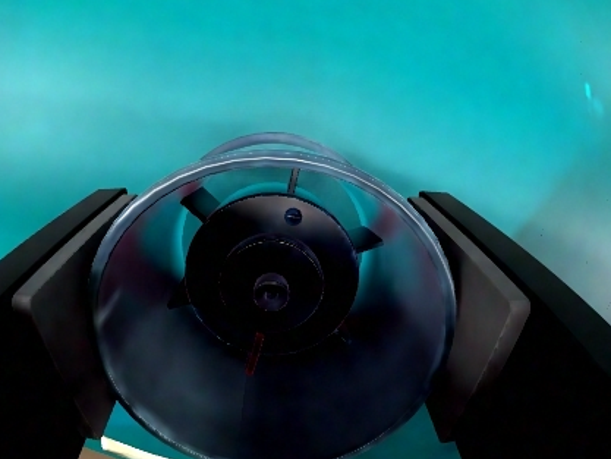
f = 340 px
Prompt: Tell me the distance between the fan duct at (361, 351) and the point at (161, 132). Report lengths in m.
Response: Looks like 0.088 meters.

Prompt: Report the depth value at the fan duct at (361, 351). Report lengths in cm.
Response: 7.0 centimeters or so.

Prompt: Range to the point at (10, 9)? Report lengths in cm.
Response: 8.0 centimeters.

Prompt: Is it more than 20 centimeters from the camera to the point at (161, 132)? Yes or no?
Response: No

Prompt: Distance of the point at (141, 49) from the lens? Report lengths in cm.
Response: Around 9.4 centimeters.

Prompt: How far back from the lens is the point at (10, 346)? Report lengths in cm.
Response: Somewhere near 2.6 centimeters.

